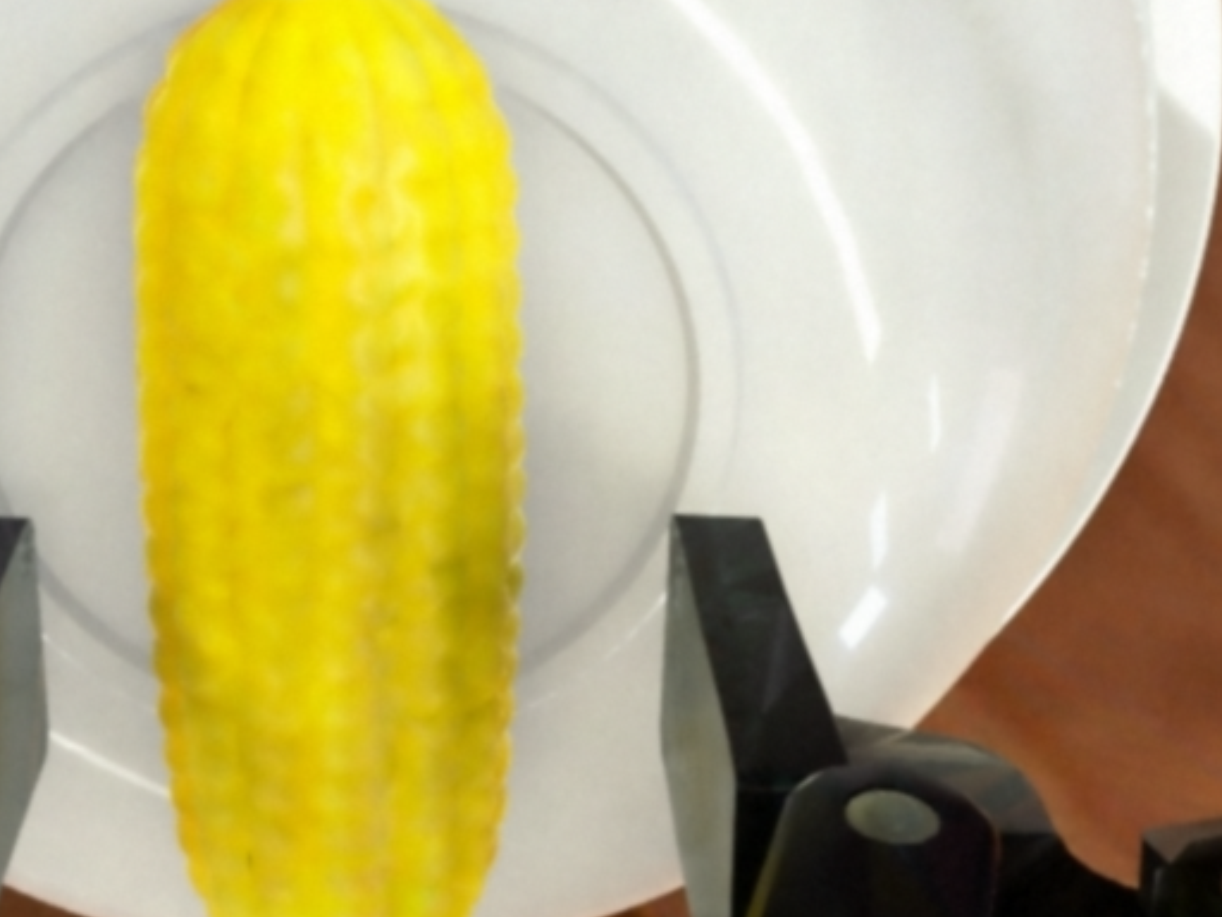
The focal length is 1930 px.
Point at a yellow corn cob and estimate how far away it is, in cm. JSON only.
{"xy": [268, 111], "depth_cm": 13.2}
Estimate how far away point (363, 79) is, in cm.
13.3
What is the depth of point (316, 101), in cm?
13.3
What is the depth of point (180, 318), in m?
0.14
